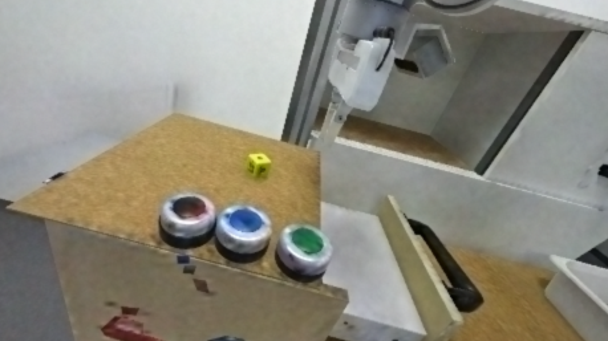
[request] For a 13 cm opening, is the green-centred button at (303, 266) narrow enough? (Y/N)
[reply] Y.
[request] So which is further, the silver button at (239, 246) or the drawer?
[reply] The drawer.
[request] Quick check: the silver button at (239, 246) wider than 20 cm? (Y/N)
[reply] N.
